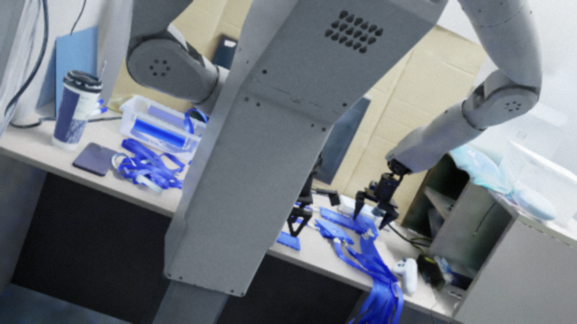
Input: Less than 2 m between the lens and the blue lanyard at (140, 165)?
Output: Yes
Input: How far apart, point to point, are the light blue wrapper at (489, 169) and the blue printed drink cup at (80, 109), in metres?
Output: 1.09 m
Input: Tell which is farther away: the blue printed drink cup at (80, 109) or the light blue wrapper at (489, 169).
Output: The light blue wrapper
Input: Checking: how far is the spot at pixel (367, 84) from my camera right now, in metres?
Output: 0.86 m
